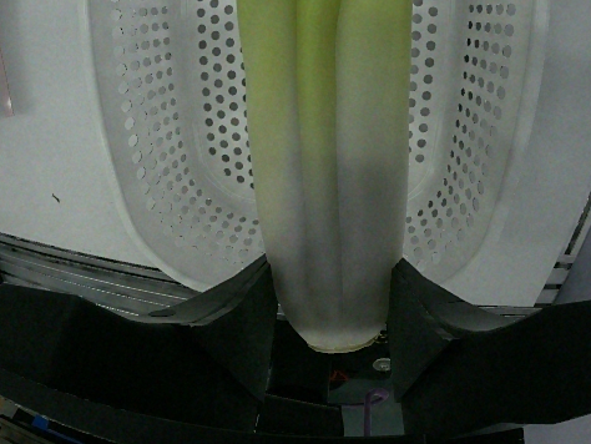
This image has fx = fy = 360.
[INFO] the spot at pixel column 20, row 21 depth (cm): 24.0
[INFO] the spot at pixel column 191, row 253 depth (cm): 34.5
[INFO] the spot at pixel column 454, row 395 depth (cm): 5.8
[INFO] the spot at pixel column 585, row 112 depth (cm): 20.7
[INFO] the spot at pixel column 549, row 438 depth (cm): 30.8
